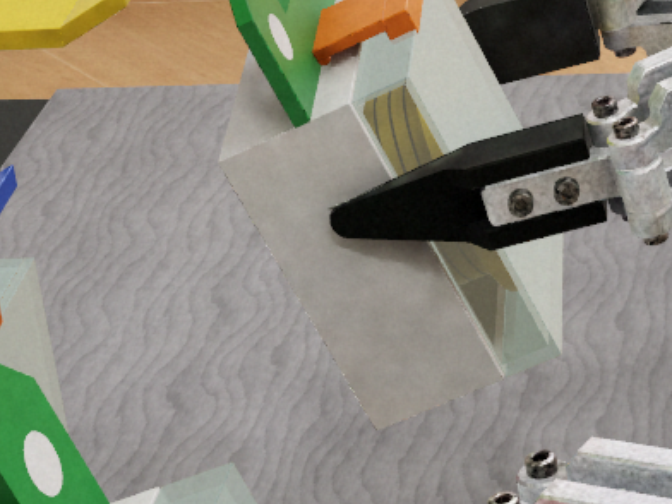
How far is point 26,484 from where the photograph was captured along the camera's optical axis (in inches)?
16.69

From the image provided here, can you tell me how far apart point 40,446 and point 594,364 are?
0.402 metres

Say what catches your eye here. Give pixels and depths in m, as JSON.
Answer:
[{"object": "clamshell box", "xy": [438, 323], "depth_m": 0.601}]

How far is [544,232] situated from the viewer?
574 millimetres

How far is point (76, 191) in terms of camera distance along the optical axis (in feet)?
3.185

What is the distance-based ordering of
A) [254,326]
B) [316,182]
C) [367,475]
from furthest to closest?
[254,326] > [367,475] > [316,182]

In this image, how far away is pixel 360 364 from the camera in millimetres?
608

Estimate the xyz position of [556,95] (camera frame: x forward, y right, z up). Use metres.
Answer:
(0.994, 0.081, 0.058)

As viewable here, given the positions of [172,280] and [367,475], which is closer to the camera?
[367,475]

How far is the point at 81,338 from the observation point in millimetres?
869

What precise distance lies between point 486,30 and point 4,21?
0.118 m

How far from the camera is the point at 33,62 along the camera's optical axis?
1.800m

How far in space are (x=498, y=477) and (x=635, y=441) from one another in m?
0.042

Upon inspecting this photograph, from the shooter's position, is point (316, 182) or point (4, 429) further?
point (316, 182)

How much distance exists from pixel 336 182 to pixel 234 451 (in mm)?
221

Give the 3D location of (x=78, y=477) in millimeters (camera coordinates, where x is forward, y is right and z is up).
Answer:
(440, -42, -37)

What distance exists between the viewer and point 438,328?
1.975ft

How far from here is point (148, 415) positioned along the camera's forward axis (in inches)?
32.23
